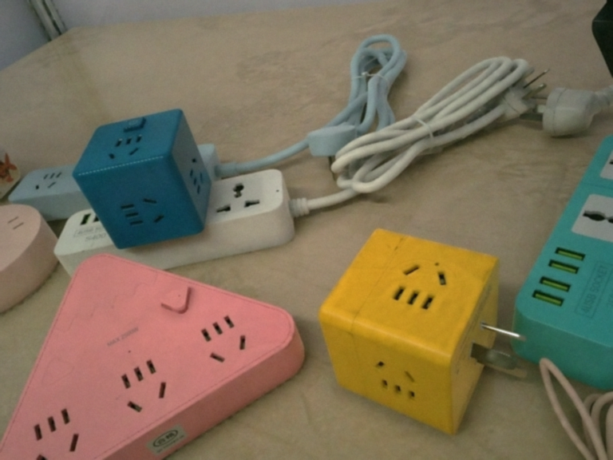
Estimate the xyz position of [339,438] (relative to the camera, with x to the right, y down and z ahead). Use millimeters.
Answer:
(15, 95, 232)

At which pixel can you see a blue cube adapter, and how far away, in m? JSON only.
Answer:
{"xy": [136, 197], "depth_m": 0.297}

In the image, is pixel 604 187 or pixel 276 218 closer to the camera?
pixel 604 187

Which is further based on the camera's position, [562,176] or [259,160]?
[259,160]

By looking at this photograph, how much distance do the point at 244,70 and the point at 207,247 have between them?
0.32 meters

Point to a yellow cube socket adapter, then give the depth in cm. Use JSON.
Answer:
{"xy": [417, 352], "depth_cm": 19.2}

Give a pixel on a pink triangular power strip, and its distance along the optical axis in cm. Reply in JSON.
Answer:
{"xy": [88, 378], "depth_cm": 24.2}

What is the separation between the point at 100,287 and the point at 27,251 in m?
0.11

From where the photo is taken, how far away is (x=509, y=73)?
14.82 inches

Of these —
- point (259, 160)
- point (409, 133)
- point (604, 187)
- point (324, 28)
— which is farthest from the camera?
point (324, 28)

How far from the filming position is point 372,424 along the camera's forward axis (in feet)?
0.77

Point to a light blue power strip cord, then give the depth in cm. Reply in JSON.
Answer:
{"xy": [261, 163], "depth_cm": 39.9}

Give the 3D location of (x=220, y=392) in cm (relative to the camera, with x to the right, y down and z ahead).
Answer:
(-4.0, 7.5, 23.4)

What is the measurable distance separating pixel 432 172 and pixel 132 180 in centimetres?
20.8

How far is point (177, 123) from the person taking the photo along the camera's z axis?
0.31 meters

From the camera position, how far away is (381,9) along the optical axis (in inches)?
25.62

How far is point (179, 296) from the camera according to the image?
10.34 inches

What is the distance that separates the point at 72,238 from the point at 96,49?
54.7 cm

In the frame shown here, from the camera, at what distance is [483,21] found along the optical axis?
0.56m

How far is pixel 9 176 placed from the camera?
18.99 inches

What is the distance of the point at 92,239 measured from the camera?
13.36 inches
